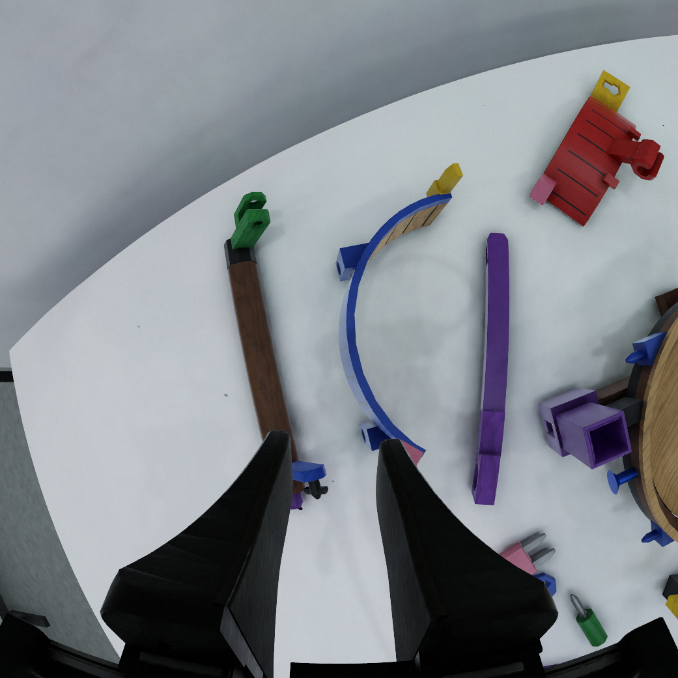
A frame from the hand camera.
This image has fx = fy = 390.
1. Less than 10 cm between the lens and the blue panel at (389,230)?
No.
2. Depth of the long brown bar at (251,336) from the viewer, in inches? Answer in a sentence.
Looking through the camera, the long brown bar at (251,336) is about 11.9 in away.
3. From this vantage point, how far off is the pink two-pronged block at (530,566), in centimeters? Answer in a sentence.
The pink two-pronged block at (530,566) is at a depth of 24.3 cm.
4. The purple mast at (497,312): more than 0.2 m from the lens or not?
Yes.
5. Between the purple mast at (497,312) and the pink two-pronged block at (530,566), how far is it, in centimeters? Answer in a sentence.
The direct distance between the pink two-pronged block at (530,566) and the purple mast at (497,312) works out to 20.4 cm.
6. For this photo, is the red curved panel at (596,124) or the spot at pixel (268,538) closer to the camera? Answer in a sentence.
Looking at the red curved panel at (596,124) and the spot at pixel (268,538), what sits nearer the lens is the spot at pixel (268,538).
